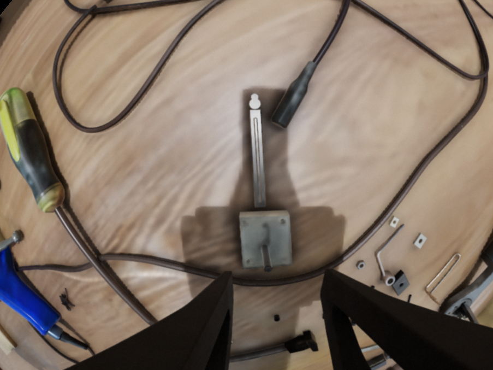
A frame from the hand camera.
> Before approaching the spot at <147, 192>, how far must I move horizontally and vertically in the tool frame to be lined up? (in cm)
8 cm to the left, 2 cm up.
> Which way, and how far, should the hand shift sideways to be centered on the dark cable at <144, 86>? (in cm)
7 cm to the left.
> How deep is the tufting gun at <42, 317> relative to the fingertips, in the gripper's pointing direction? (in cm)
2 cm.
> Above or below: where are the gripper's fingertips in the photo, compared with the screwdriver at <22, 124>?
Below.
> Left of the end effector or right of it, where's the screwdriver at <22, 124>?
Left.
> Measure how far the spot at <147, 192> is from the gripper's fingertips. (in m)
0.10 m.
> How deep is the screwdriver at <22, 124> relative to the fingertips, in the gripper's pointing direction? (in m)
0.04 m.
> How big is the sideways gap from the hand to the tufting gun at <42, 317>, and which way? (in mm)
249 mm to the left.
